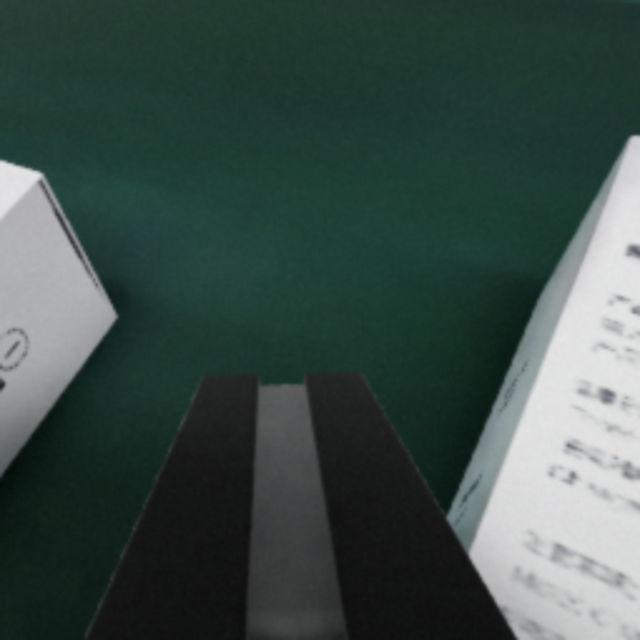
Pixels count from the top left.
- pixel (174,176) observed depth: 16 centimetres.
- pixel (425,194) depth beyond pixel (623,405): 9 centimetres.
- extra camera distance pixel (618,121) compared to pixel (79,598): 8 centimetres.
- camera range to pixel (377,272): 14 centimetres.
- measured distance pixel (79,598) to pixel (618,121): 18 centimetres.
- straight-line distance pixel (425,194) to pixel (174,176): 7 centimetres.
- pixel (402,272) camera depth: 14 centimetres.
